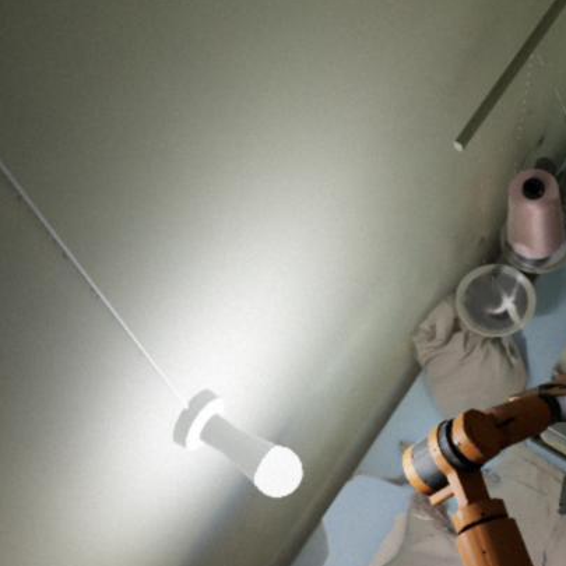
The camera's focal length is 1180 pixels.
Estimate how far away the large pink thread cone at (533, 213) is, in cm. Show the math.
True size ≈ 8.7 cm
Opposite edges: (508, 213), (563, 213)
Apparent size = 563 - 508 = 55 px
Distance = focal length * true size / apparent size = 1180 * 8.7 / 55 = 186.7 cm
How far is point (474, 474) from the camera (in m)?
1.380
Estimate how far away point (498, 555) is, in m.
1.297
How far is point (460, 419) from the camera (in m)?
1.362
